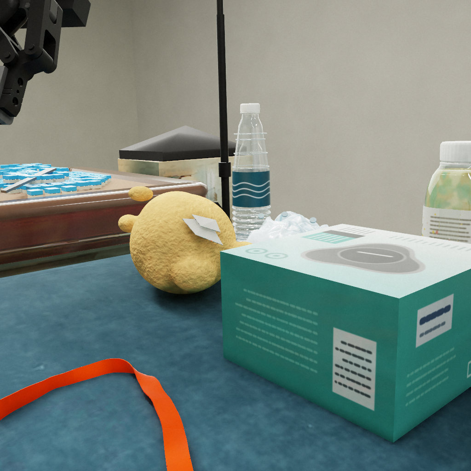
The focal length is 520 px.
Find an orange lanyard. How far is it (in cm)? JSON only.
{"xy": [146, 383], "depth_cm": 39.5}
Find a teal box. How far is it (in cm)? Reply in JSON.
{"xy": [317, 329], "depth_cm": 35.6}
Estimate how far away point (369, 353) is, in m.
0.325
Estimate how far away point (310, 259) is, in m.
0.393
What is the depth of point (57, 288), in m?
0.655
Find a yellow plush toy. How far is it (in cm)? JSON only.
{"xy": [197, 226], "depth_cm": 55.6}
